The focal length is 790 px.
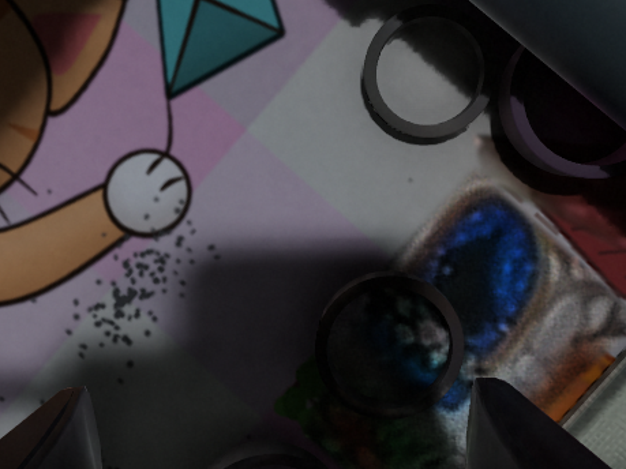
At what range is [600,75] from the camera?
0.104 meters

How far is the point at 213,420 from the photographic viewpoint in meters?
0.144

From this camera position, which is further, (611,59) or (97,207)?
(97,207)

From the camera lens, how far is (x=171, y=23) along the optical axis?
0.136 m

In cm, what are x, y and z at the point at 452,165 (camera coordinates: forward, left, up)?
(13.6, -2.4, 1.2)

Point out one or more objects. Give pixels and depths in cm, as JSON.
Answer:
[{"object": "dark ring", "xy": [418, 400], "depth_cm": 13.8}]

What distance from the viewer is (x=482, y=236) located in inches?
5.42

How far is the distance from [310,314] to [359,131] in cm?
3.3

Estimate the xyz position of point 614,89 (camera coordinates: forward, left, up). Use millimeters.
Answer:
(104, -39, 19)

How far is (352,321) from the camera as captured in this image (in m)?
0.141

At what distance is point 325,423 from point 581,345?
47 mm

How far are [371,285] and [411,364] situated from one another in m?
0.018

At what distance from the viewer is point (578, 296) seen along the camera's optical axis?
5.44 inches

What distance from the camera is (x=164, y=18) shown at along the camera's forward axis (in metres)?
0.136

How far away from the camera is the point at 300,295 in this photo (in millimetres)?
141

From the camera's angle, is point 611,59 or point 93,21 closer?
point 611,59

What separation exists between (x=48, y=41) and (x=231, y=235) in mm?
47
